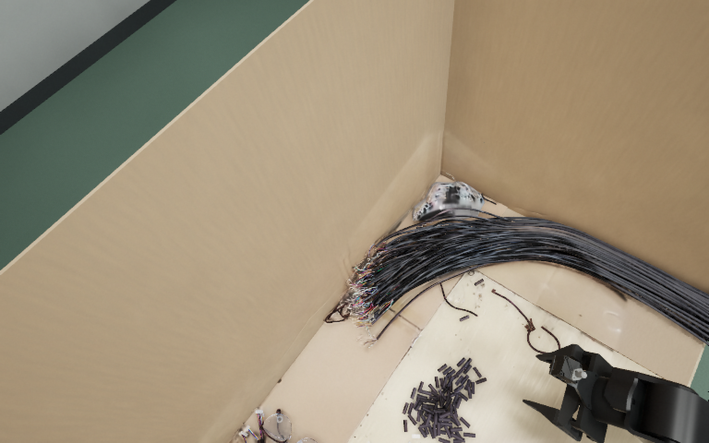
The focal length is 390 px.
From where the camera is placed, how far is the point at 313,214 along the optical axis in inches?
22.18

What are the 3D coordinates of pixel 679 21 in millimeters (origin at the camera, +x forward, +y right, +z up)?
(429, 359, 220)

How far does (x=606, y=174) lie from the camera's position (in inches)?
25.56

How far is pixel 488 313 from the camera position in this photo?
0.79 metres

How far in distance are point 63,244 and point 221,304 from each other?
0.733 ft

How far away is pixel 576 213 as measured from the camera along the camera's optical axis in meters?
0.77

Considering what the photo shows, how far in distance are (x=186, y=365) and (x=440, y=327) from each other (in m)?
0.49

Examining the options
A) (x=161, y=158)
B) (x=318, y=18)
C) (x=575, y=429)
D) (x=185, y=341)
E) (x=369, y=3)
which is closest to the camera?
(x=161, y=158)

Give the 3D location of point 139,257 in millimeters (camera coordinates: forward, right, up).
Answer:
(350, -193, -32)

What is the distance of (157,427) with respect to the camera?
0.52 meters

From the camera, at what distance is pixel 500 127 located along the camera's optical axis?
28.19 inches

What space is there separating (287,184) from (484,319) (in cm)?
52.6

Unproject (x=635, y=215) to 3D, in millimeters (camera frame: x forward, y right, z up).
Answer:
(678, 490, 10)

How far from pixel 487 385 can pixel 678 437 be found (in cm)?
33.2

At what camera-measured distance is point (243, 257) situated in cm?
47.7

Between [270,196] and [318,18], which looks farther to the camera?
[270,196]

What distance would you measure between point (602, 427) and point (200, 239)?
0.56 metres

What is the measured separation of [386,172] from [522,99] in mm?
252

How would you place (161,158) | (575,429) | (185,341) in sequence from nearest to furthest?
(161,158)
(185,341)
(575,429)

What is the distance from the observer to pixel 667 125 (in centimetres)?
52.4

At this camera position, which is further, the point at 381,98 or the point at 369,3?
the point at 381,98

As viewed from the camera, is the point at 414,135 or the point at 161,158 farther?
the point at 414,135

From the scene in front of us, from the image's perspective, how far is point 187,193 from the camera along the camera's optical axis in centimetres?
35.8
